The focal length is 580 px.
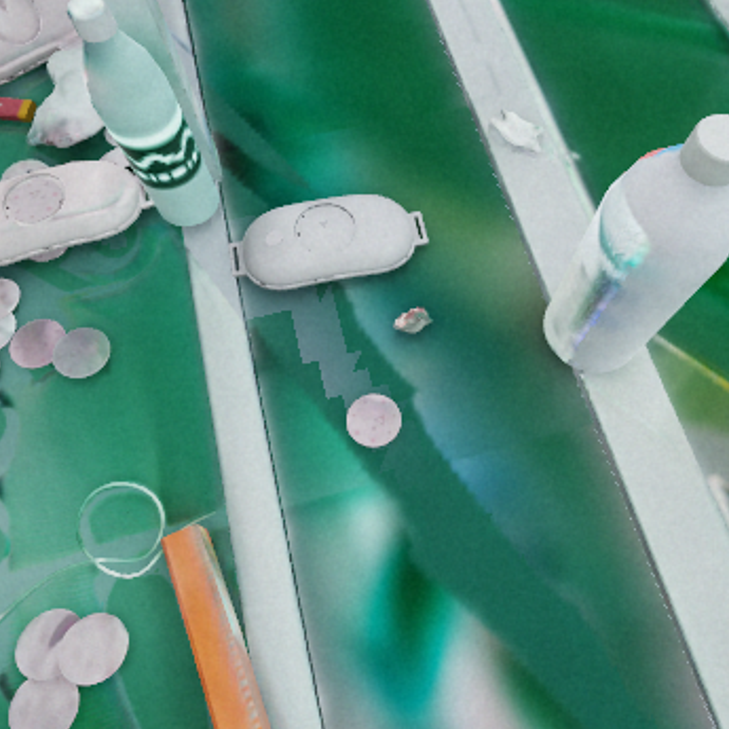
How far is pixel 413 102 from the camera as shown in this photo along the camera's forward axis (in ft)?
2.223

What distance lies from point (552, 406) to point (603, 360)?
0.064 m

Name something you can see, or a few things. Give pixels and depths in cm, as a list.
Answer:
- white housing (286, 260): 57.3 cm

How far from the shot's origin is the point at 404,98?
0.681 meters

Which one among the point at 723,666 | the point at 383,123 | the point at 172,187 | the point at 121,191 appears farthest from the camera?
the point at 383,123

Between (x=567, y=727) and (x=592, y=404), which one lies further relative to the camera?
(x=592, y=404)

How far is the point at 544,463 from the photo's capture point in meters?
0.513

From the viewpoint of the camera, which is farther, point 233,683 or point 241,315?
point 241,315

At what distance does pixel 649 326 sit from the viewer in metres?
0.440

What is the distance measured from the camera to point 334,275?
0.578m

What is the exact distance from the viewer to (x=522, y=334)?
561mm

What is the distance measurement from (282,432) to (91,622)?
20.6 centimetres

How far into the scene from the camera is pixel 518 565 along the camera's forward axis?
0.483 meters

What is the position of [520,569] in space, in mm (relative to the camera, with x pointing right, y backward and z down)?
(135, -481, 174)

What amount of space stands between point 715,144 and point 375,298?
336 millimetres

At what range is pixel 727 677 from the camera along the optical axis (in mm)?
441

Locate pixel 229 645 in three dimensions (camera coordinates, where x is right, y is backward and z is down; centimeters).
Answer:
(-9.5, -43.5, 20.4)

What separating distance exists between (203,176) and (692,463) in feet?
1.744
